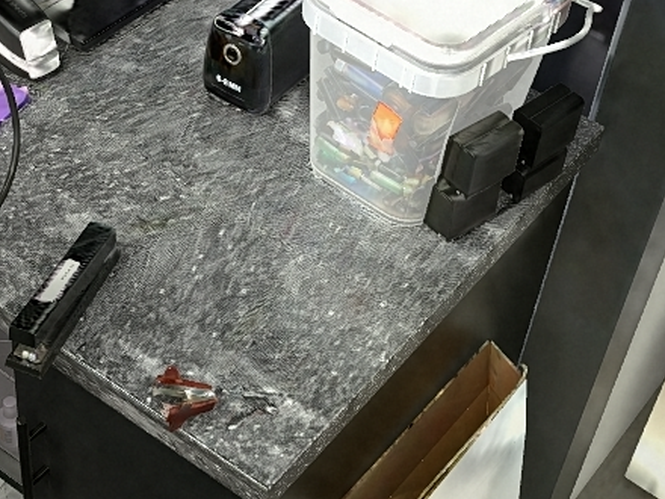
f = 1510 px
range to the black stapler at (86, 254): 1.42 meters
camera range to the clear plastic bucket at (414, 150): 1.46 meters
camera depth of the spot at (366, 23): 1.38 meters
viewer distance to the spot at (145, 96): 1.64 meters
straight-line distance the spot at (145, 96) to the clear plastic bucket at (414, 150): 0.34 meters
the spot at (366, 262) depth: 1.51 meters
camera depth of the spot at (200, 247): 1.50 meters
